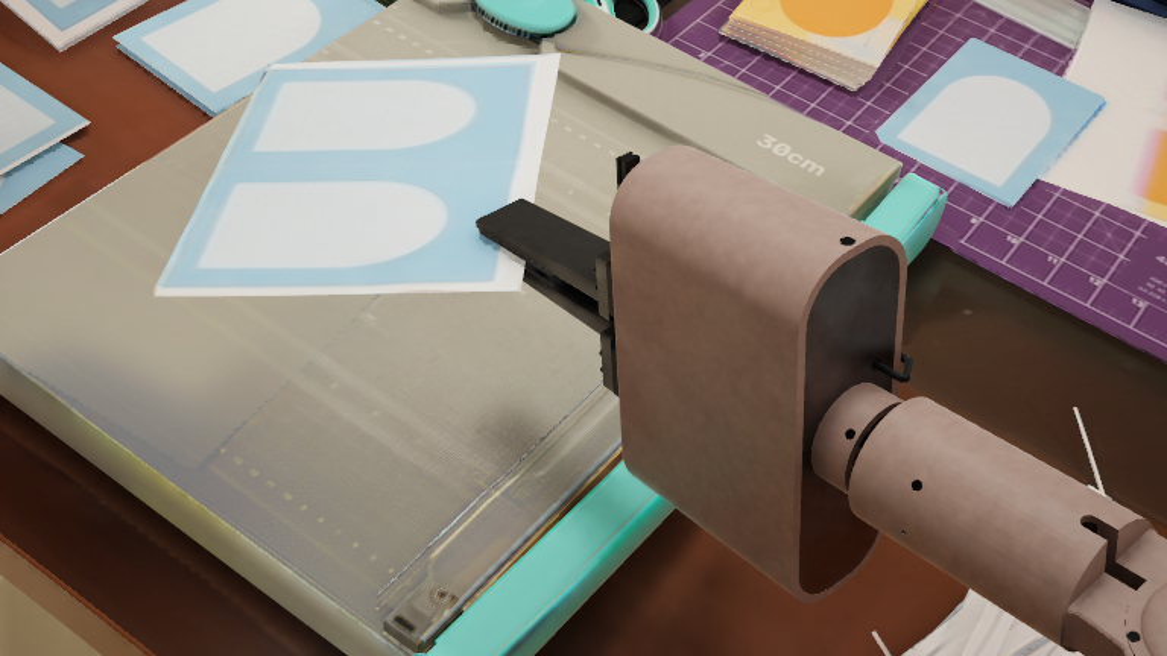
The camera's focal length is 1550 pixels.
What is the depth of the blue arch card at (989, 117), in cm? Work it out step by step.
Actual size ≈ 9.5 cm
Edge pixels: (924, 84), (1058, 153)
Size in the image = √((1058 - 924)² + (153 - 84)²) = 151 px
Depth = focal length · actual size / size in the image = 1550 · 9.5 / 151 = 97.5 cm
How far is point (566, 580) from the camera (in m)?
0.64
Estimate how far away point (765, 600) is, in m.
0.71
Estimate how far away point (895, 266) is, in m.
0.51
